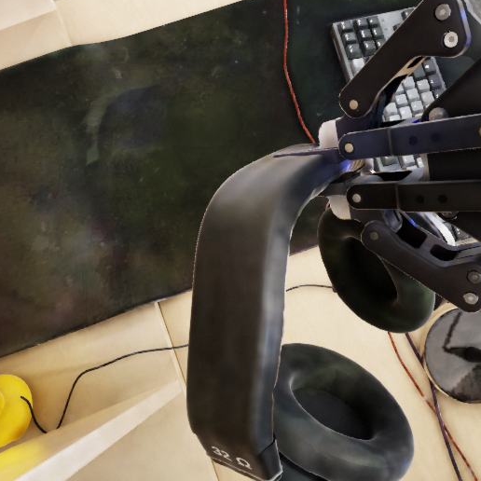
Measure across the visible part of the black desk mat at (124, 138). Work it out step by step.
Real span ≈ 40.1 cm
Edges: (98, 43), (169, 298)
Span in the image = √((169 - 98)² + (298 - 43)²) = 265 px
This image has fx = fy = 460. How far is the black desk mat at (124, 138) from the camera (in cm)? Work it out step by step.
Distance = focal length × real span / span in the image = 460 × 40.1 / 265 = 69.6 cm
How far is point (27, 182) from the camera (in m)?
0.648
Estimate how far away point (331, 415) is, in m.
0.283
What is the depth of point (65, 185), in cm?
64.2
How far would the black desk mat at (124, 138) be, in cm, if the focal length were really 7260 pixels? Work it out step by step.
Distance = focal length × real span / span in the image = 7260 × 40.1 / 265 = 1098.6 cm
